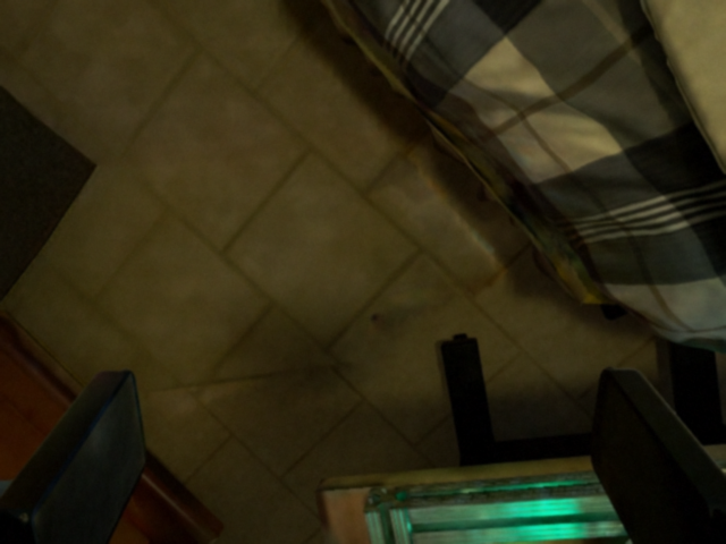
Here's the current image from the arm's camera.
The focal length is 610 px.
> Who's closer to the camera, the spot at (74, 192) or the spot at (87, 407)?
The spot at (87, 407)
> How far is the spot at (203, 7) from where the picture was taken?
Roughly 1.22 metres
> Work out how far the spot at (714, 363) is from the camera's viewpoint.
Roughly 1.06 metres
